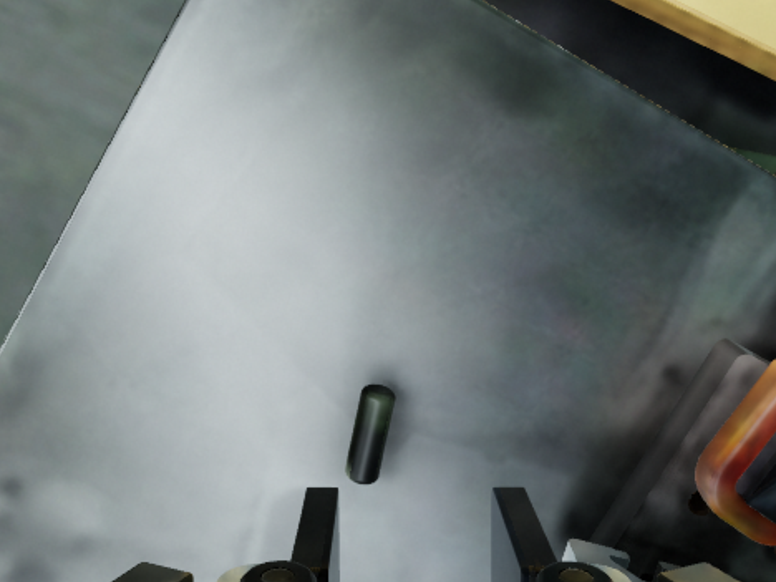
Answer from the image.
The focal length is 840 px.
Measured against the claw, the dark cylinder lies left.
Measured against the claw, pixel [246, 402] lies left.
In the camera picture, the jaws need to travel toward the dark cylinder by going up.
